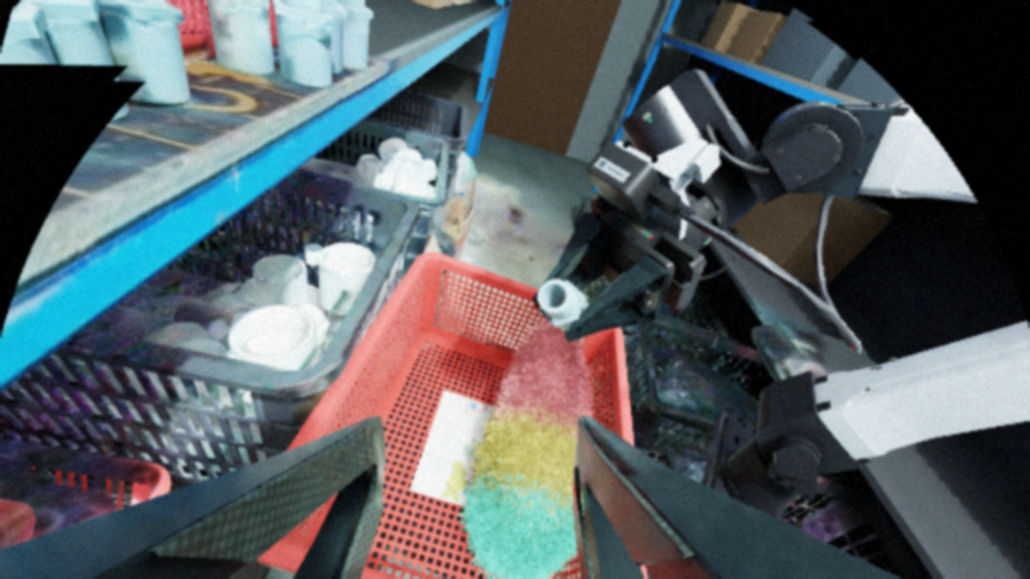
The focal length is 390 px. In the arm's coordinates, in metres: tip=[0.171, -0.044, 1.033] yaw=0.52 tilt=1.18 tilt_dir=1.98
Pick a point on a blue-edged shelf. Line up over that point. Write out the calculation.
Blue-edged shelf: pixel (118, 267)
Spot straight below the gripper: below the picture
Gap right in the picture ~ -0.138 m
Gap up in the picture ~ 0.067 m
Picture right, in the arm's axes = (cos(yaw), sin(yaw)) = (cos(0.52), sin(0.52)) = (0.868, 0.497)
Picture up, in the arm's axes = (-sin(yaw), cos(yaw)) = (-0.497, 0.868)
Move = gap right * picture right + gap up * picture up = -0.138 * (0.868, 0.497) + 0.067 * (-0.497, 0.868) = (-0.153, -0.010) m
New position = tip + move = (0.171, -0.044) + (-0.153, -0.010) = (0.018, -0.054) m
Length of the move = sqrt((-0.153)**2 + (-0.010)**2) = 0.153 m
Already lined up (within 0.02 m)? 0.153 >= 0.02, so no
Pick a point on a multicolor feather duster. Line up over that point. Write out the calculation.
Multicolor feather duster: pixel (535, 528)
Spot straight below the gripper: below the picture
Gap right in the picture ~ 0.098 m
Gap up in the picture ~ 0.074 m
Picture right, in the arm's axes = (cos(yaw), sin(yaw)) = (cos(0.52), sin(0.52)) = (0.868, 0.497)
Picture up, in the arm's axes = (-sin(yaw), cos(yaw)) = (-0.497, 0.868)
Move = gap right * picture right + gap up * picture up = 0.098 * (0.868, 0.497) + 0.074 * (-0.497, 0.868) = (0.048, 0.113) m
New position = tip + move = (0.171, -0.044) + (0.048, 0.113) = (0.219, 0.069) m
Length of the move = sqrt(0.048**2 + 0.113**2) = 0.123 m
Already lined up (within 0.02 m)? 0.123 >= 0.02, so no
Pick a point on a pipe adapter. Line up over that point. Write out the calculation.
Pipe adapter: pixel (559, 312)
Spot straight below the gripper: below the picture
Gap right in the picture ~ 0.062 m
Gap up in the picture ~ 0.145 m
Picture right, in the arm's axes = (cos(yaw), sin(yaw)) = (cos(0.52), sin(0.52)) = (0.868, 0.497)
Picture up, in the arm's axes = (-sin(yaw), cos(yaw)) = (-0.497, 0.868)
Move = gap right * picture right + gap up * picture up = 0.062 * (0.868, 0.497) + 0.145 * (-0.497, 0.868) = (-0.018, 0.157) m
New position = tip + move = (0.171, -0.044) + (-0.018, 0.157) = (0.153, 0.113) m
Length of the move = sqrt((-0.018)**2 + 0.157**2) = 0.158 m
Already lined up (within 0.02 m)? 0.158 >= 0.02, so no
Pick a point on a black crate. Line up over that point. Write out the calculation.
Black crate: pixel (288, 402)
Spot straight below the gripper: below the picture
Gap right in the picture ~ -0.121 m
Gap up in the picture ~ 0.135 m
Picture right, in the arm's axes = (cos(yaw), sin(yaw)) = (cos(0.52), sin(0.52)) = (0.868, 0.497)
Picture up, in the arm's axes = (-sin(yaw), cos(yaw)) = (-0.497, 0.868)
Move = gap right * picture right + gap up * picture up = -0.121 * (0.868, 0.497) + 0.135 * (-0.497, 0.868) = (-0.172, 0.057) m
New position = tip + move = (0.171, -0.044) + (-0.172, 0.057) = (-0.001, 0.013) m
Length of the move = sqrt((-0.172)**2 + 0.057**2) = 0.181 m
Already lined up (within 0.02 m)? 0.181 >= 0.02, so no
